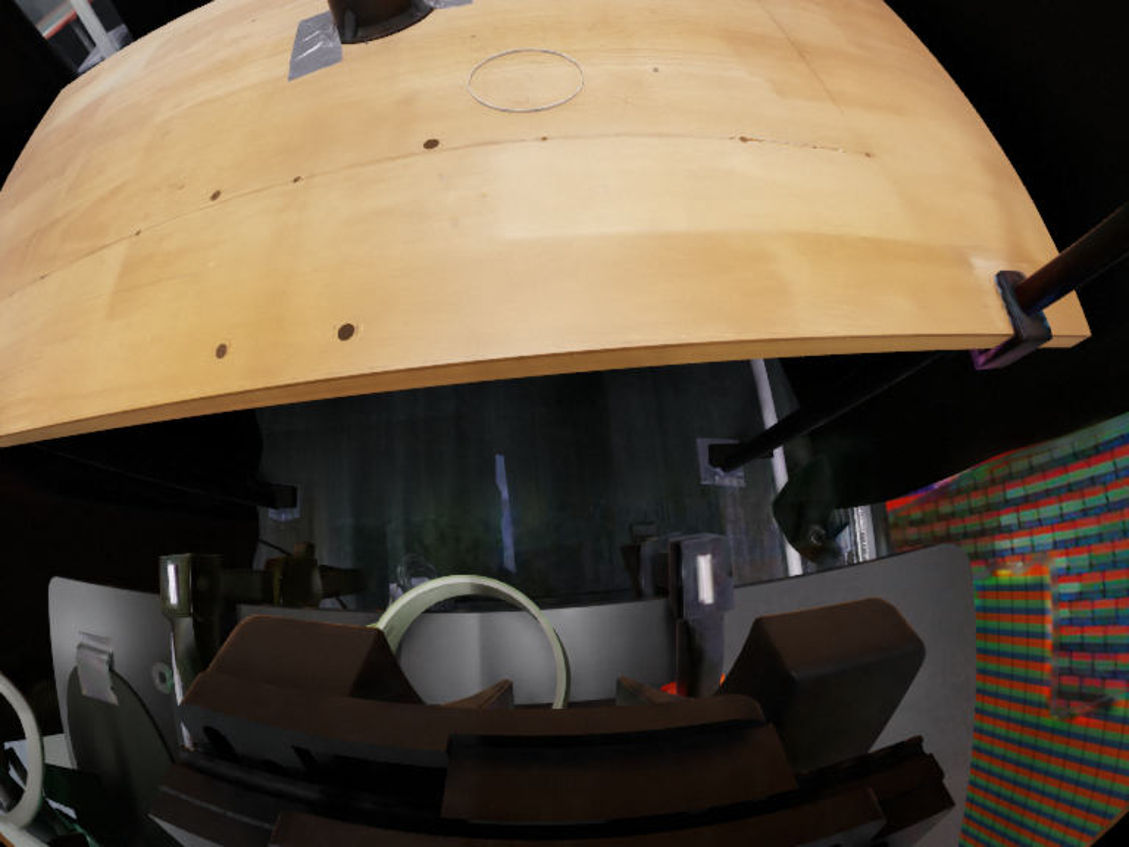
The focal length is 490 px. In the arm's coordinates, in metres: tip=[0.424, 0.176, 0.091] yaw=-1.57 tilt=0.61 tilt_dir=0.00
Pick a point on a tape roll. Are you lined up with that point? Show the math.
Tape roll: at (391, 628)
Going straight down, the gripper lands at: (563, 669)
Gap right in the picture ~ -0.073 m
Gap up in the picture ~ 0.013 m
Picture right, in the arm's axes = (cos(yaw), sin(yaw)) = (cos(-1.57), sin(-1.57)) = (0.001, -1.000)
Picture up, in the arm's axes = (-sin(yaw), cos(yaw)) = (1.000, 0.001)
Move = gap right * picture right + gap up * picture up = -0.073 * (0.001, -1.000) + 0.013 * (1.000, 0.001) = (0.013, 0.073) m
New position = tip + move = (0.424, 0.176) + (0.013, 0.073) = (0.437, 0.249) m
Length of the move = sqrt(0.013**2 + 0.073**2) = 0.074 m
Lined up (within 0.02 m)? 0.074 >= 0.02, so no
